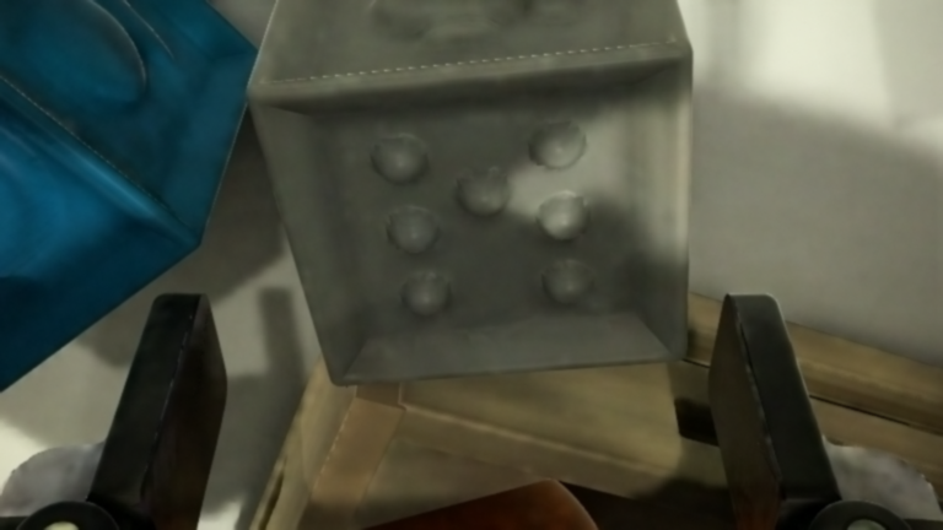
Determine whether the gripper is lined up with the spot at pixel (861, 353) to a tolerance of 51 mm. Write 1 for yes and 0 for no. 0
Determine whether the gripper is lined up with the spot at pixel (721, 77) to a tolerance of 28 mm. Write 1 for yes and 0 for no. 0
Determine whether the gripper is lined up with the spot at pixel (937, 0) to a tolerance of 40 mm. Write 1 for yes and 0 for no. 0
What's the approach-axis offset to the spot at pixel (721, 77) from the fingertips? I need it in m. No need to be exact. 0.04 m
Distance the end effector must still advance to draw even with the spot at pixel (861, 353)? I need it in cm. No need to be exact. 4 cm
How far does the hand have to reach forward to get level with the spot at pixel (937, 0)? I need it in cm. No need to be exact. 4 cm
